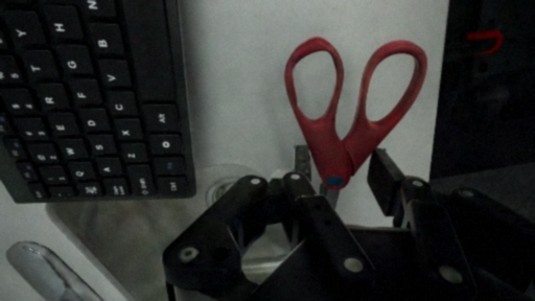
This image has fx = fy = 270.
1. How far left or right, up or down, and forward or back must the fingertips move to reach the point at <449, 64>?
16.1 centimetres right, 3.7 centimetres up and 20.3 centimetres forward.
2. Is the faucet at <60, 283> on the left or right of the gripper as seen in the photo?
Left.
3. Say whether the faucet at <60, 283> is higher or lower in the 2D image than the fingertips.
Lower.
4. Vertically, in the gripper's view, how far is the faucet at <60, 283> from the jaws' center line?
23.1 centimetres down.
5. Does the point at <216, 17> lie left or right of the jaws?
Left.
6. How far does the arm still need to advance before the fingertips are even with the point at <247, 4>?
5.2 centimetres.
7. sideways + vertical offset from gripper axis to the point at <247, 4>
6.2 centimetres left and 9.1 centimetres up.
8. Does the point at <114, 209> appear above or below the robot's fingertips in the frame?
Below.
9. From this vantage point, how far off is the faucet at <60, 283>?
35.9 centimetres.
